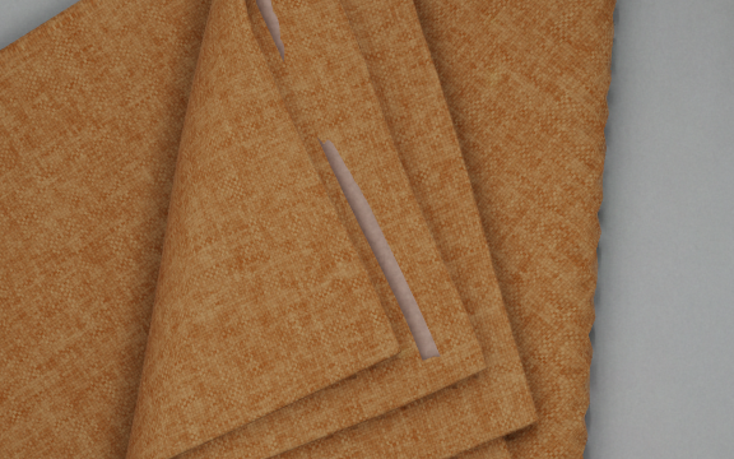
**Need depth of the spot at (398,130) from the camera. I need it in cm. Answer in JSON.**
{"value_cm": 97.5}

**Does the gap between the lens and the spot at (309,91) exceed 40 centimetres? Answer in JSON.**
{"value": true}

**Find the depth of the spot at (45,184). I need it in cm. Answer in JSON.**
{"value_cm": 100.1}

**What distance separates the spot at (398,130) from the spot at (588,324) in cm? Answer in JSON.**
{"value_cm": 9.2}

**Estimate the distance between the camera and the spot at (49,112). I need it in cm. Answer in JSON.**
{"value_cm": 100.4}

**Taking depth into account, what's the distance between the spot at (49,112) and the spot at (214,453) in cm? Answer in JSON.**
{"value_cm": 13.8}

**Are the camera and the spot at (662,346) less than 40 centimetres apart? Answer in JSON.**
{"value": false}

